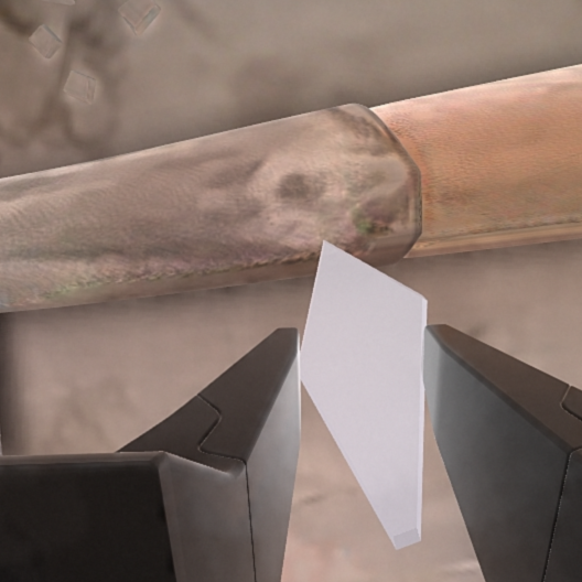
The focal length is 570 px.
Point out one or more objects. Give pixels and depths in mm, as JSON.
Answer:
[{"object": "pointed flat shard", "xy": [354, 352], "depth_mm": 107}]

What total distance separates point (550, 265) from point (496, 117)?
0.177 ft

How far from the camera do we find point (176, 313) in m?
0.184

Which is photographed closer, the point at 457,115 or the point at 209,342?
the point at 457,115

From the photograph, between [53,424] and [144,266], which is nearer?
[144,266]

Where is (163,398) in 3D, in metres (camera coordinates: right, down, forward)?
(-0.041, 0.035, 0.187)

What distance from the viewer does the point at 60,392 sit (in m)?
0.193

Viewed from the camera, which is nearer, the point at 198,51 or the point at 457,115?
the point at 457,115

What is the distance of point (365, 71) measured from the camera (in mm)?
167

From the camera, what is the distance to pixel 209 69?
0.175m

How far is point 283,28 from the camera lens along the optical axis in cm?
17.0

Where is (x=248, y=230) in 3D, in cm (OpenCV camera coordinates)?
(-1.0, -1.4, 14.0)

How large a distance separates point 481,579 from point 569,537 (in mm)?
137

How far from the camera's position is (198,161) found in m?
0.144

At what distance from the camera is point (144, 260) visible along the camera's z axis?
0.485 ft

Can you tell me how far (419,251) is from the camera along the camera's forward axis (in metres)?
0.141

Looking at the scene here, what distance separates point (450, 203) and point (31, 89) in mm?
136

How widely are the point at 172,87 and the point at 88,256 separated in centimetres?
6.2
